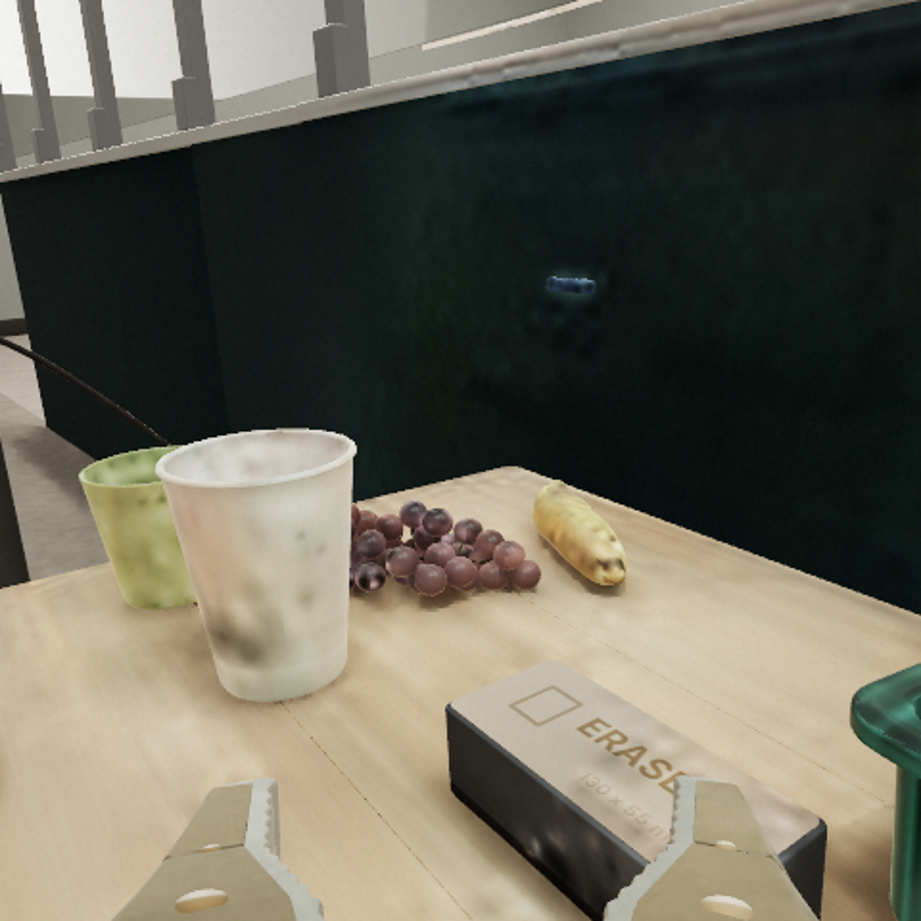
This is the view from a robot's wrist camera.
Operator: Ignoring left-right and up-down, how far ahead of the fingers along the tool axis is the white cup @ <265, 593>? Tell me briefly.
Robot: 0.180 m forward.
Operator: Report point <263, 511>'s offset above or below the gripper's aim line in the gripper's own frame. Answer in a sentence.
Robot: The gripper's vertical error to point <263, 511>, expressed in its own frame, is 0.055 m up.
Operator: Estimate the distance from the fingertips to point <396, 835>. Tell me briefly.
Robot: Around 0.132 m, I'd say.
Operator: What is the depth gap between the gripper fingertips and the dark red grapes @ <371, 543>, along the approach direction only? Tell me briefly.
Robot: 0.310 m.
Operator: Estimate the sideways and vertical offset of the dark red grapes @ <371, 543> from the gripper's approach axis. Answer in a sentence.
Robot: In the gripper frame, pointing the fingers straight at the dark red grapes @ <371, 543> calls for a shift of 0.069 m left and 0.023 m up.
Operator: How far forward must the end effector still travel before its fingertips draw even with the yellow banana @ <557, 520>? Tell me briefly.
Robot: 0.340 m forward.
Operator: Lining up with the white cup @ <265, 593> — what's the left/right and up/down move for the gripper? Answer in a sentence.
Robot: 0.095 m left and 0.019 m up should do it.
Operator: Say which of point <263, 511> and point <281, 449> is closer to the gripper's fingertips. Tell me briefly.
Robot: Looks like point <263, 511>.
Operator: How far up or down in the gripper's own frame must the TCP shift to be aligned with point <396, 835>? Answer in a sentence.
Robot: The up/down move of the end effector in its own frame that lines it up with point <396, 835> is 0.056 m down.
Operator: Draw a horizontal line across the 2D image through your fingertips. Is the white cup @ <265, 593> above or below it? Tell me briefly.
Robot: The white cup @ <265, 593> appears above the fingertips in the 2D image.
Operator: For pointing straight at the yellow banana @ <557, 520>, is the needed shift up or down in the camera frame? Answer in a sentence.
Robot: Nudge it up.
